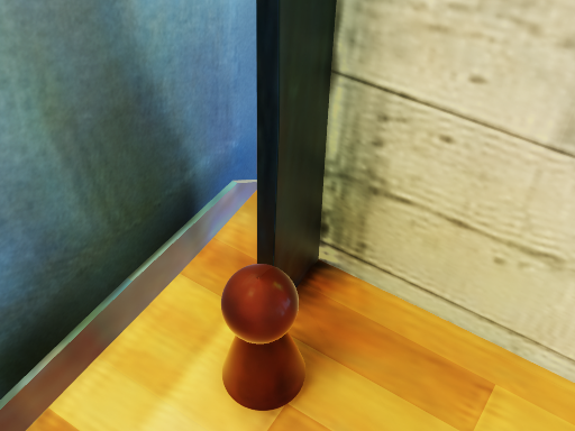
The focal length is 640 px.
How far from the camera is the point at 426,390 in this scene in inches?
11.51

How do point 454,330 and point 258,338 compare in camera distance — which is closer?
point 258,338

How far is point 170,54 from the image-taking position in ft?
1.223

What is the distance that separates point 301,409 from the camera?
28.6cm

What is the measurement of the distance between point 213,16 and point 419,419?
0.261m

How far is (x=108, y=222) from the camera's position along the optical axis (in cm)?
37.8

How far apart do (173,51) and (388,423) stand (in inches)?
9.29

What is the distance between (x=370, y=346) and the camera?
30.8cm

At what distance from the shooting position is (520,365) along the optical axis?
0.987 ft

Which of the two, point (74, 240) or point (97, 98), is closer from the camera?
point (97, 98)

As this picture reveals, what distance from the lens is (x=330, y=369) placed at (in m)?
0.299

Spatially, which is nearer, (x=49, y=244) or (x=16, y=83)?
(x=16, y=83)

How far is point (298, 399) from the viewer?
0.289 meters

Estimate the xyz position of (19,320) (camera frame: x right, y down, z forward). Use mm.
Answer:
(-144, 57, 346)

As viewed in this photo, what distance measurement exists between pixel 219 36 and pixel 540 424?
28.4 centimetres

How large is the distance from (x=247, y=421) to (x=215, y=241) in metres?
0.106

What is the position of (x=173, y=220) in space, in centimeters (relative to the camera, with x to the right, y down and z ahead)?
(-7.7, 0.3, 43.7)

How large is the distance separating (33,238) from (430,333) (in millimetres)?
207

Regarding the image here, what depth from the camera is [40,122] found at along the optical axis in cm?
31.3

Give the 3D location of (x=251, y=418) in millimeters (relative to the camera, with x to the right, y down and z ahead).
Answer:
(-16, 89, 283)

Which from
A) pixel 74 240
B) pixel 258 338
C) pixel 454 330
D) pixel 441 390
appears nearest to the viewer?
pixel 258 338

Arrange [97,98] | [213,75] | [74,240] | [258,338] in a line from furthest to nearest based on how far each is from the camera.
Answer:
[213,75]
[74,240]
[97,98]
[258,338]

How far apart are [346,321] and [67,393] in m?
0.134
